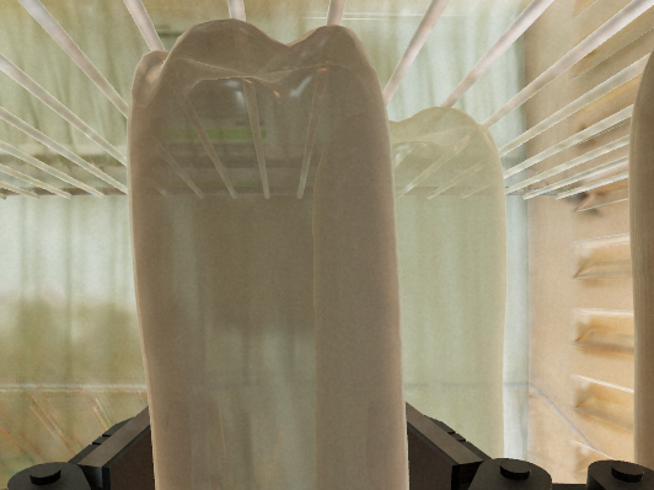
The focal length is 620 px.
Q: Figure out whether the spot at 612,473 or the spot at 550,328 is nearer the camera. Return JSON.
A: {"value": "spot at 612,473"}
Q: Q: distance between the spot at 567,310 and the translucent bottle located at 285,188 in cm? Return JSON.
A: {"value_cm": 36.7}
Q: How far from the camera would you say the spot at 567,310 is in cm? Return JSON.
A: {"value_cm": 42.2}
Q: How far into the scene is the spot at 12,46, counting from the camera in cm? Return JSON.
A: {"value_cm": 45.6}
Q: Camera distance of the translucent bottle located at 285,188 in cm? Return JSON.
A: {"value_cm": 9.9}
